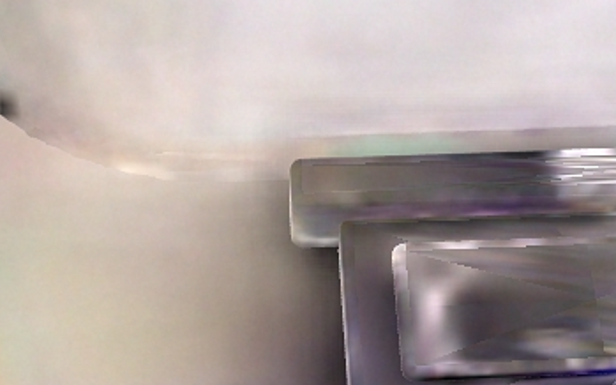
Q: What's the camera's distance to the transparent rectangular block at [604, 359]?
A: Somewhere near 14.4 cm.
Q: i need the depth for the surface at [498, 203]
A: The camera is 15.3 cm from the surface at [498, 203].
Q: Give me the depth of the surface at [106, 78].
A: Approximately 15.5 cm.
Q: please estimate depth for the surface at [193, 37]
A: It's 14.4 cm away.
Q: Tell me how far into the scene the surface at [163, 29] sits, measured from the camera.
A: Somewhere near 14.3 cm.
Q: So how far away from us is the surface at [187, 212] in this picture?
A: About 16.5 cm from the camera.
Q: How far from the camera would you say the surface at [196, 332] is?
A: 15.7 cm, roughly.
